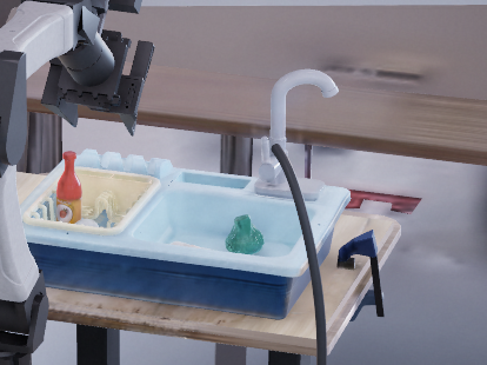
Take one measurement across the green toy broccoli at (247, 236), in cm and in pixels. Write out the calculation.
Physical size: about 4.6 cm
Endpoints: (230, 229), (263, 244)
Apparent size = sqrt((263 - 230)^2 + (244 - 229)^2) = 36 px
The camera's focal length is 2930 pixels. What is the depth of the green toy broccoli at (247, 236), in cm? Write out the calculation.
Distance from the camera = focal length * physical size / apparent size = 2930 * 4.6 / 36 = 374.4 cm
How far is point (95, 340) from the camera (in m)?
3.961
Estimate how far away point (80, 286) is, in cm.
372.7
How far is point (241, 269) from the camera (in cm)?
361.9
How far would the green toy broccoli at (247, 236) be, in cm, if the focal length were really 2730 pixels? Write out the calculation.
Distance from the camera = focal length * physical size / apparent size = 2730 * 4.6 / 36 = 348.8 cm
